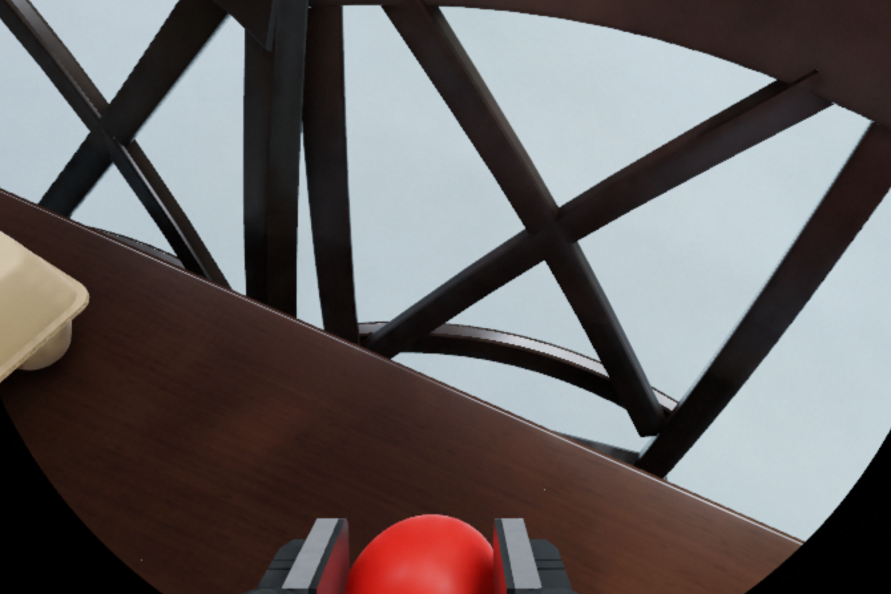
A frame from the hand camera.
Prompt: lateral delta fingertips to the wooden dining chair at pixel [886, 19]
Options: left 243 millimeters | right 243 millimeters
Response: right 243 millimeters

Prompt: My camera shows the wooden dining chair at pixel [886, 19]; should I move up or down in this frame to point straight at it?
Options: up | down
Response: up

Prompt: The dining chair at pixel [267, 279]: still ahead of the fingertips after they advance 740 millimeters in the direction they face?
Options: Yes | No
Response: No

